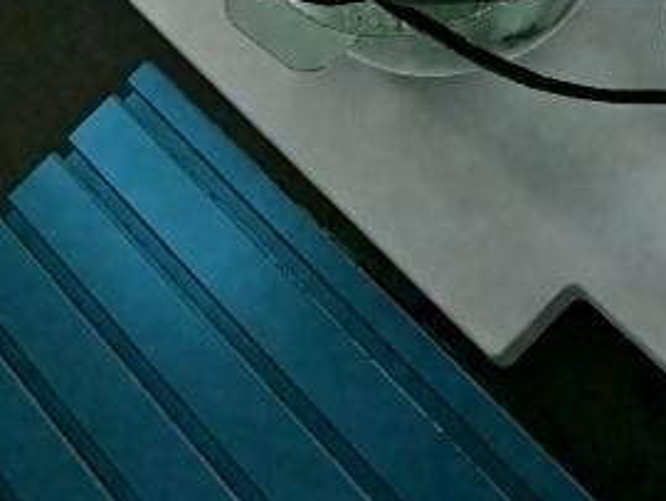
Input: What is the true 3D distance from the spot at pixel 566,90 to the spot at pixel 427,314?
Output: approx. 83.4 cm
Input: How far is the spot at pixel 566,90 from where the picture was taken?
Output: approx. 35.6 cm
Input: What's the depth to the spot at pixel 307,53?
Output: approx. 61.6 cm
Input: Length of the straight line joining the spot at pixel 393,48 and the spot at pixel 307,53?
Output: approx. 3.9 cm
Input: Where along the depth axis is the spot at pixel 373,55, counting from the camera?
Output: approx. 63.7 cm
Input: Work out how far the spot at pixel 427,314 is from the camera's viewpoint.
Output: approx. 118.4 cm
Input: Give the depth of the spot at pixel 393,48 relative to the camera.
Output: approx. 61.9 cm
